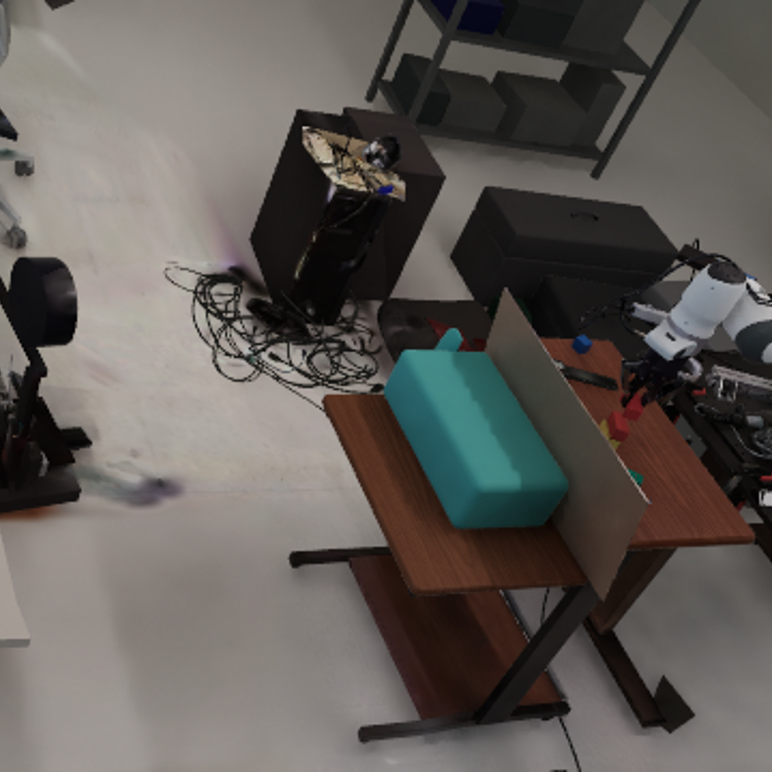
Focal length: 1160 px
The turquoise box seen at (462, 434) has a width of 24 cm.
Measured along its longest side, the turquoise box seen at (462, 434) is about 43 cm.
